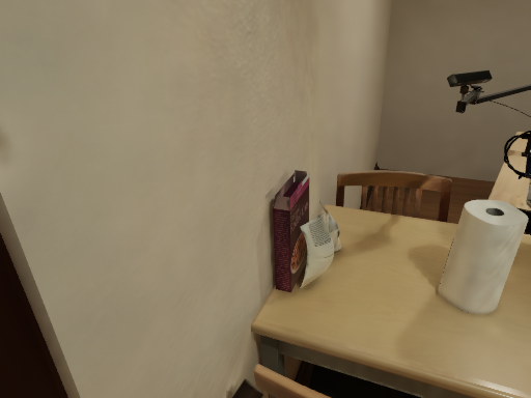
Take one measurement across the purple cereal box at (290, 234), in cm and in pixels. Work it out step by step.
Real size ≈ 34.2 cm
Edges: (290, 176), (290, 292)
Size in pixels = 292 - 176 = 116 px
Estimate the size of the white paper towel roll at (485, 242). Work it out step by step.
Real size ≈ 30.8 cm
Edges: (463, 310), (500, 201)
Size in pixels = √((500 - 463)² + (310 - 201)²) = 115 px
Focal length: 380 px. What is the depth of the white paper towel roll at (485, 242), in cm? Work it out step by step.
Distance from the camera = focal length · real size / size in pixels = 380 · 30.8 / 115 = 101.8 cm
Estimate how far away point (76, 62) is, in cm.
40.9
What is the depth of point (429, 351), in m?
0.92
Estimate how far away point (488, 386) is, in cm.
82.9
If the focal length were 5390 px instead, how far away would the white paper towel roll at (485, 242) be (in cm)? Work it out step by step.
Distance from the camera = focal length · real size / size in pixels = 5390 · 30.8 / 115 = 1443.6 cm
